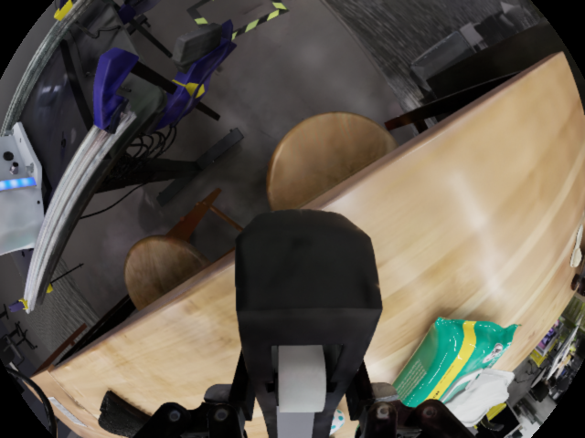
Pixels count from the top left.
<question>Should the end effector go left or right so it's aligned with the folded black cloth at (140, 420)?
a: left
b: right</question>
<answer>a</answer>
<question>camera to the folded black cloth distance pls
a: 8.2 in
b: 4.1 in</question>
<answer>a</answer>
<question>Up-down offset from the TCP line to the folded black cloth, per the wrist camera?
a: down 11.7 in
b: up 11.7 in</question>
<answer>a</answer>
